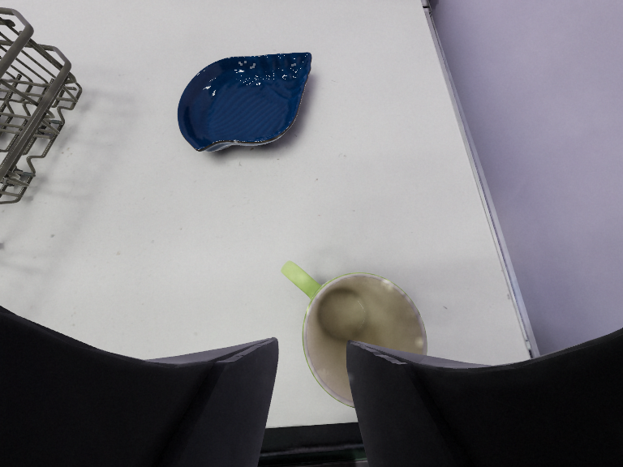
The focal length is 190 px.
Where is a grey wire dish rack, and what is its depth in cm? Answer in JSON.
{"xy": [23, 134], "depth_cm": 21.3}
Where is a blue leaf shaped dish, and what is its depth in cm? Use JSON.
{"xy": [265, 84], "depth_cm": 30.2}
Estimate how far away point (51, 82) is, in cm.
29.0
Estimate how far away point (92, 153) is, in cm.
28.3
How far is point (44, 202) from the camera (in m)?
0.265
